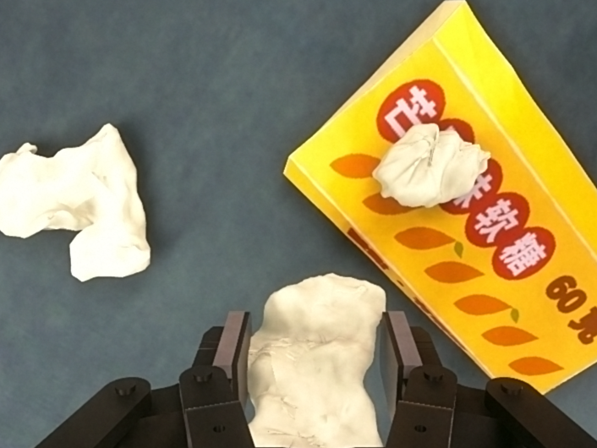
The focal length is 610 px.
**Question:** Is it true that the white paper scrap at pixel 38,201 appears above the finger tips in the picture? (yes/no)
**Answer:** Yes.

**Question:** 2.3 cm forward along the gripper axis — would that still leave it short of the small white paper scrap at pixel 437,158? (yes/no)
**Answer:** Yes.

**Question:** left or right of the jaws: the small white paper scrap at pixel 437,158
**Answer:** right

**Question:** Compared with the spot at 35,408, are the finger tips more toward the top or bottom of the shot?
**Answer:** Top.

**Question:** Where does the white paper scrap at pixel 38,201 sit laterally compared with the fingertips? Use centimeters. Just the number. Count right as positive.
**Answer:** -11

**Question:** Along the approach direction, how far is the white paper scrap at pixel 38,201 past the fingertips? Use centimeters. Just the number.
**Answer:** 6

